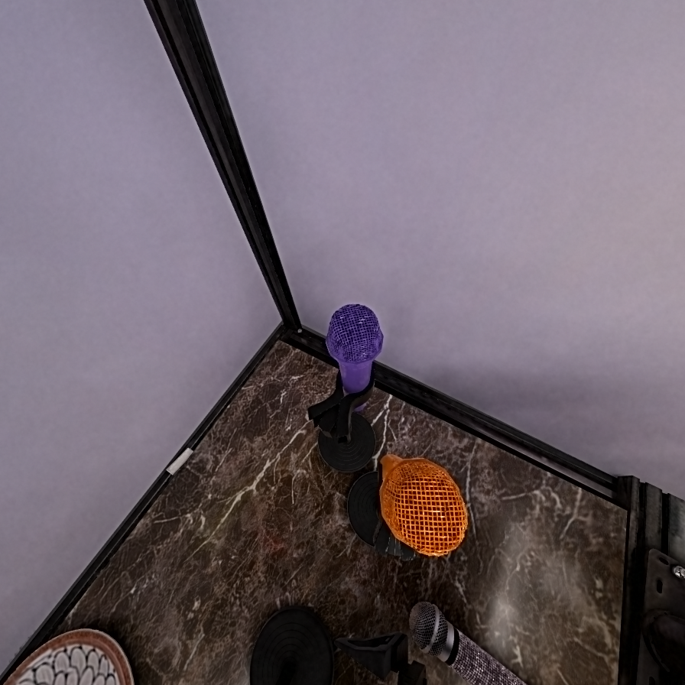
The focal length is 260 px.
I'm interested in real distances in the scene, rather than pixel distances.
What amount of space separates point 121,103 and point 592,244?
45.0 centimetres

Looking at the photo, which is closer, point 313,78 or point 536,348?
point 313,78

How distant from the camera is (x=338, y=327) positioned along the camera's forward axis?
0.206 metres

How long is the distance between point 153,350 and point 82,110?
27.4 centimetres

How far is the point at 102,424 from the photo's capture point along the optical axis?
0.360 m

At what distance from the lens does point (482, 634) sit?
0.375 meters

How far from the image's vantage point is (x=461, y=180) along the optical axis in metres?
0.243

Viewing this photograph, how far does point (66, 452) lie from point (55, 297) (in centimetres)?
21.5

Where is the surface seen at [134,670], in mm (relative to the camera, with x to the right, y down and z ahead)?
(-301, 469, 367)

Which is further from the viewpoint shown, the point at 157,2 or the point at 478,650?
the point at 478,650

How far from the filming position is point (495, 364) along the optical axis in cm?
42.1

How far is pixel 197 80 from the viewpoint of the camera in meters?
0.269

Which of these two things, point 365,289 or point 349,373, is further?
point 365,289

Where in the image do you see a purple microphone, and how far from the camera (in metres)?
(343, 344), 0.207 metres

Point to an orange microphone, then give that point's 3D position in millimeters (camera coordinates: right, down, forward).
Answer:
(422, 488), at (43, 79, 145)

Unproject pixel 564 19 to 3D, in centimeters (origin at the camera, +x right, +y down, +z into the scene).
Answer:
(12.5, -18.4, 15.3)

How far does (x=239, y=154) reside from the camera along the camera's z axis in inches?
13.61

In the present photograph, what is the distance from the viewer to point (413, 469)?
159 mm

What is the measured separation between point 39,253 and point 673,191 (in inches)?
20.09
